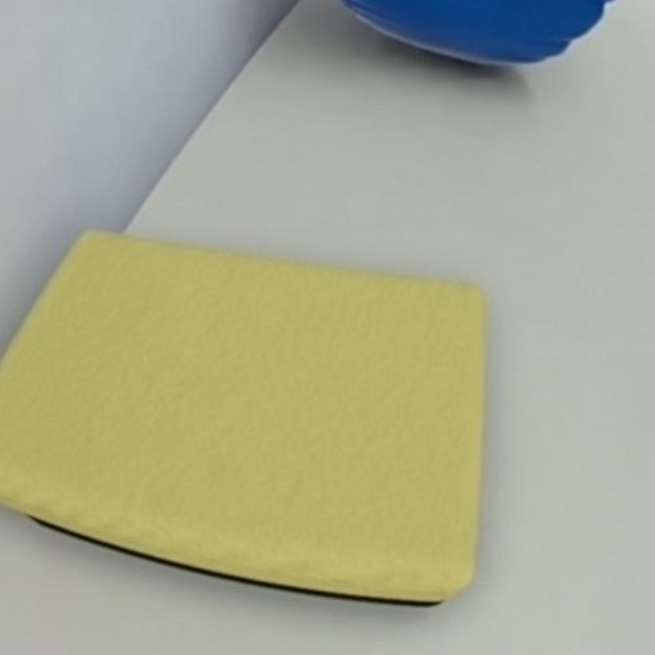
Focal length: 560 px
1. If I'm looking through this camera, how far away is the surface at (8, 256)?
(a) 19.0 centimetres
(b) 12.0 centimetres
b
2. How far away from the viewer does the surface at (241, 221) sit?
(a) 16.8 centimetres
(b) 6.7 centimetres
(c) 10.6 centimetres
a
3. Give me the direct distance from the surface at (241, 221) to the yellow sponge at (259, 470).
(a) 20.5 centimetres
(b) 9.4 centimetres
b
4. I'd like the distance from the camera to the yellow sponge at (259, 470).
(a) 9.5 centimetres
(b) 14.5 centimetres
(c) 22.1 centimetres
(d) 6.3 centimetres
a
